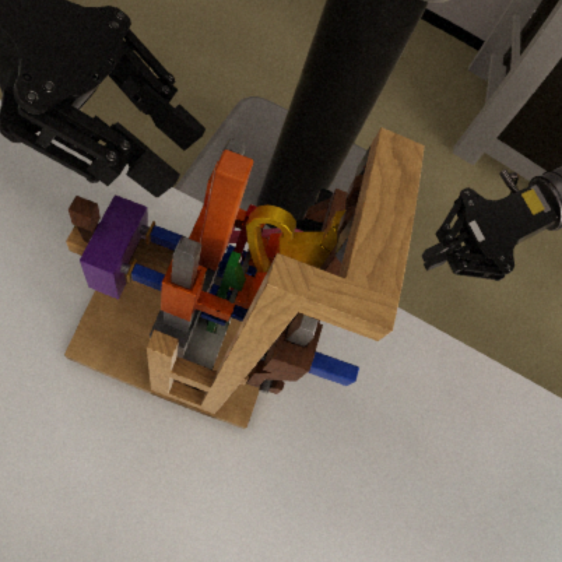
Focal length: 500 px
The camera sees the purple block at pixel x=106, y=277 at a depth of 295 mm.
Comparing the spot at x=193, y=365 and the spot at x=361, y=13, the smaller distance from the camera belongs to the spot at x=193, y=365.
Seen from the camera, the spot at x=37, y=18 lies at a depth of 174 mm.
Out of the spot at x=350, y=210 and the spot at x=112, y=267, the one further from the camera is the spot at x=112, y=267.
The distance from the camera to the spot at x=105, y=24 comes out to 203 mm.
From the viewpoint of this photo, the spot at x=306, y=336 is 235 mm away.
